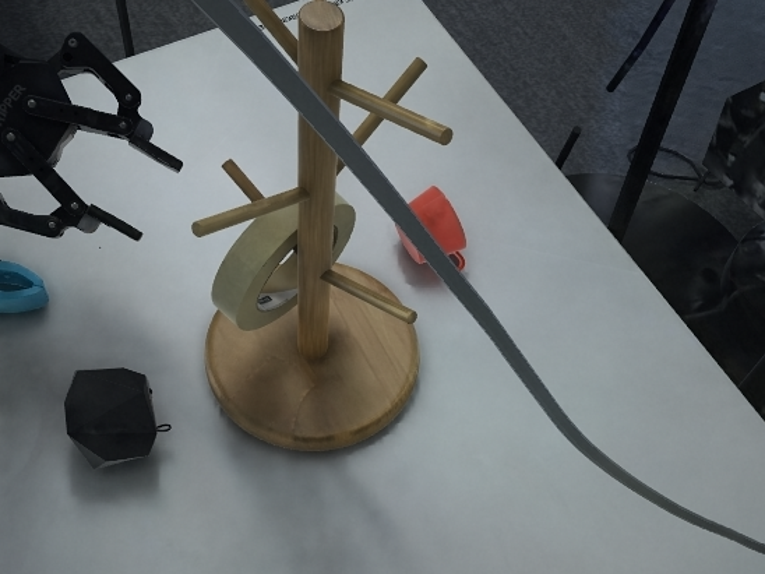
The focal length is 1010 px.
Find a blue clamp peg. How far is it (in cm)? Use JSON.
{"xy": [32, 298], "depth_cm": 77.0}
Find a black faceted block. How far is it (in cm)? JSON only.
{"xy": [112, 400], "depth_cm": 69.9}
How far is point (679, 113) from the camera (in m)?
1.990
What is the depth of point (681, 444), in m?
0.797
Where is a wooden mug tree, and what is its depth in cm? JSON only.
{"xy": [345, 326], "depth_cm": 79.6}
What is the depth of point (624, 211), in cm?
141.4
